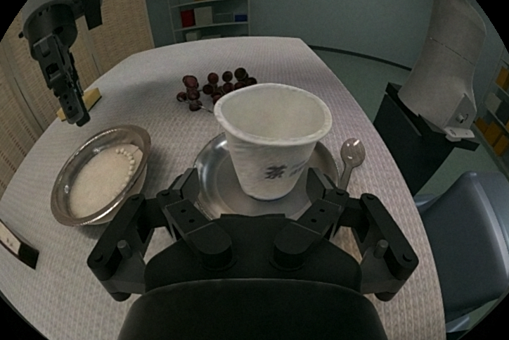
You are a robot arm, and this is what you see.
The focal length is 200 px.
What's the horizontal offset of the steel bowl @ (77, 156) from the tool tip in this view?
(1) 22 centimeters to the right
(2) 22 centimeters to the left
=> (2) 22 centimeters to the left
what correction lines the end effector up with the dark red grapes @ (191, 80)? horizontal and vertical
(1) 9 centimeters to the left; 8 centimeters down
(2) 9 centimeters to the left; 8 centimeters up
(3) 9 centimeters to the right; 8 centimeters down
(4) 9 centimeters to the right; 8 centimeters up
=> (2) 9 centimeters to the left; 8 centimeters up
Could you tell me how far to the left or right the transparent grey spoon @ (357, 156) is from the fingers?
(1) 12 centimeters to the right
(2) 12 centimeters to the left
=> (1) 12 centimeters to the right
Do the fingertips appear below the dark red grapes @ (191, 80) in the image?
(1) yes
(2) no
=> (1) yes
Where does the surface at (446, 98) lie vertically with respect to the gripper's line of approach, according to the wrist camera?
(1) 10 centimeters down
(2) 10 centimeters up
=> (2) 10 centimeters up
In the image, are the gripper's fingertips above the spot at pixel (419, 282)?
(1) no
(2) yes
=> (2) yes
